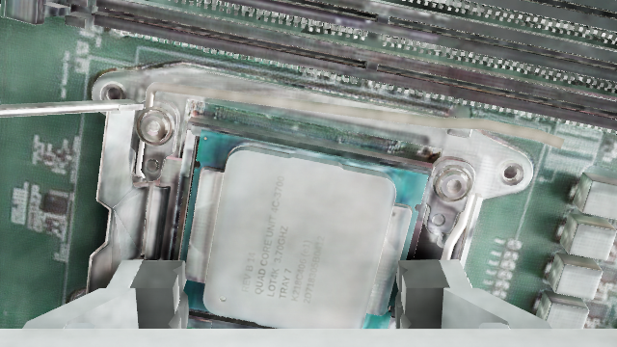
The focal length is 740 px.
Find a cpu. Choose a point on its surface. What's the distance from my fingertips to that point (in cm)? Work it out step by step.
Where the fingertips would meet: pixel (291, 284), depth ≈ 18.1 cm
Cpu: pixel (292, 226), depth ≈ 17.0 cm
Forward = object depth - fingertip depth = 17.0 - 18.1 = -1.1 cm
Right of the fingertips ≈ 0.0 cm
Down from the fingertips ≈ -1.5 cm
Distance = √(forward² + right² + down²) = √((-1.1)² + 0.0² + (-1.5)²) = 1.9 cm
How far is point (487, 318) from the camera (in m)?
0.15
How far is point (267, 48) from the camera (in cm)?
16.2
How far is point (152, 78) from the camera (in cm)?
16.8
